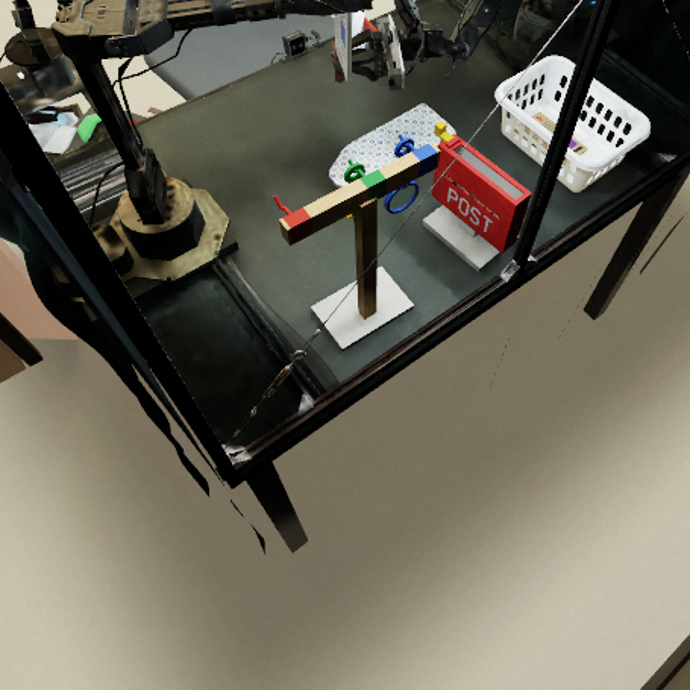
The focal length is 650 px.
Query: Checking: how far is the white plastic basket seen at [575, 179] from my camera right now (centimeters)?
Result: ~120.0 cm.
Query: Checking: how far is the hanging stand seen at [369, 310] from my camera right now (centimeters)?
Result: ~110.0 cm.
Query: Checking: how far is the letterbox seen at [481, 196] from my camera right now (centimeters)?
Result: ~106.8 cm.
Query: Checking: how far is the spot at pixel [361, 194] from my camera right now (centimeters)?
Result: ~82.9 cm.
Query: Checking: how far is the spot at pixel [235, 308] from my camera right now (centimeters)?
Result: ~115.7 cm.
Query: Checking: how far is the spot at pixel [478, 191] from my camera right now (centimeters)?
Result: ~106.7 cm.
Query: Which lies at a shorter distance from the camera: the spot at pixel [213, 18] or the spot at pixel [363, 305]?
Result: The spot at pixel [213, 18].
